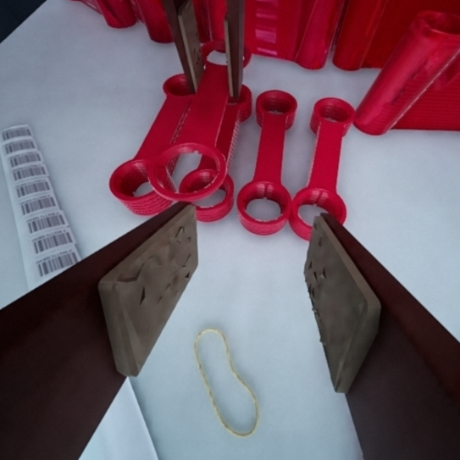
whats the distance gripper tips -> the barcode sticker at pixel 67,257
5.7 inches.
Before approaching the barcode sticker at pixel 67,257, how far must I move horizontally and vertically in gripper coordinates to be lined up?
Left by 5.0 inches, down by 1.6 inches.
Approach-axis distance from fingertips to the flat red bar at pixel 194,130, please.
2.7 inches.
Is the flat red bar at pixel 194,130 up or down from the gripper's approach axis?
Up.
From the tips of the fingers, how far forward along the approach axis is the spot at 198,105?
3.4 inches.
